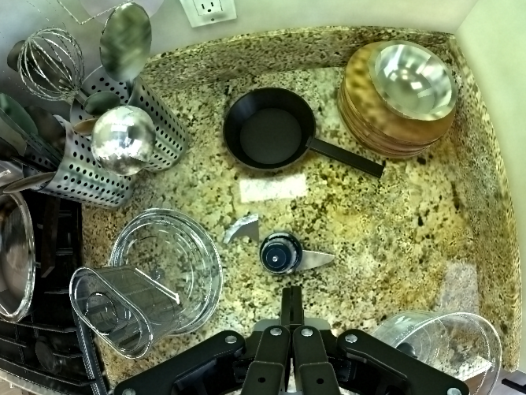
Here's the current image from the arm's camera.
Relative to where the jaws point in the wrist view, the ladle near (120, 136) is 0.102 metres up.
Ignoring sideways offset, the ladle near (120, 136) is ahead of the fingertips along the tool axis by 0.078 metres.
The gripper's remaining advance to be level with the small steel bowl near (406, 76) is 0.271 metres.
The gap between the jaw tips and the small black skillet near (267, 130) is about 0.341 metres.
